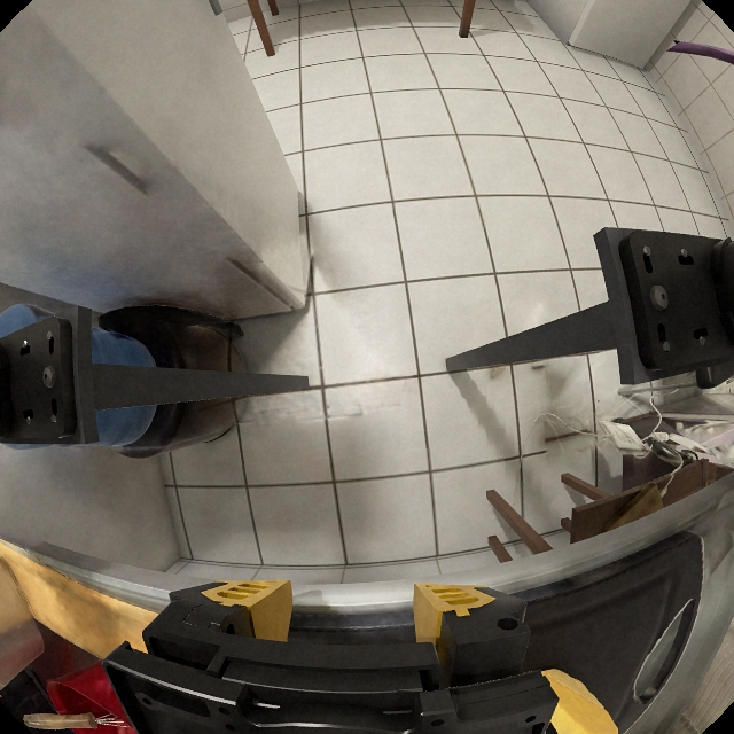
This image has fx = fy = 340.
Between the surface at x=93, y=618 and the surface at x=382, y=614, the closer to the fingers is the surface at x=382, y=614.
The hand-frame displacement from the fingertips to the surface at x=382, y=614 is 1.4 centimeters to the right, 1.4 centimeters down and 0.6 centimeters forward.
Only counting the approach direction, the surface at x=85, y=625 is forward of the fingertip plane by 2.9 centimeters.
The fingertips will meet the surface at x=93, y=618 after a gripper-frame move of 20.1 centimeters to the left, 8.4 centimeters down and 2.7 centimeters forward.
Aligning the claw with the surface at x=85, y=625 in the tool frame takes 21.8 centimeters to the left and 9.9 centimeters down.
